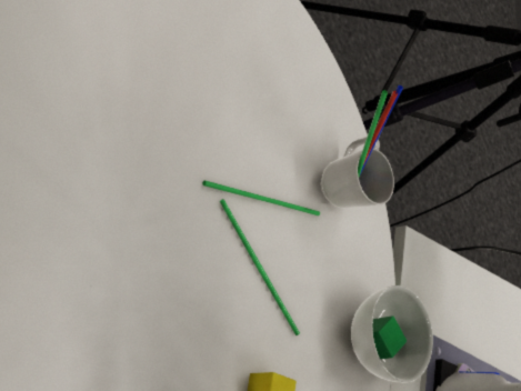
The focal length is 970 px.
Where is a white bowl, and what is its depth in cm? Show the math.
Position in the image: (379, 301)
Edges: (391, 286), (391, 381)
Span in pixels = 381 - 286 = 95 px
Physical span ≈ 14.8 cm
Distance from the camera = focal length · physical span / span in pixels = 970 · 14.8 / 95 = 151.1 cm
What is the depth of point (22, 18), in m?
1.291
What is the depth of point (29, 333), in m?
1.202
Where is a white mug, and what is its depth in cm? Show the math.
Position in the image: (377, 190)
Edges: (323, 194), (388, 163)
Span in pixels = √((388 - 323)² + (194 - 163)²) = 72 px
Physical span ≈ 11.8 cm
Distance from the camera = focal length · physical span / span in pixels = 970 · 11.8 / 72 = 159.0 cm
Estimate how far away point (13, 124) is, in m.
1.249
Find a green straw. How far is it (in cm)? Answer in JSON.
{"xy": [211, 183], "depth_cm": 144.1}
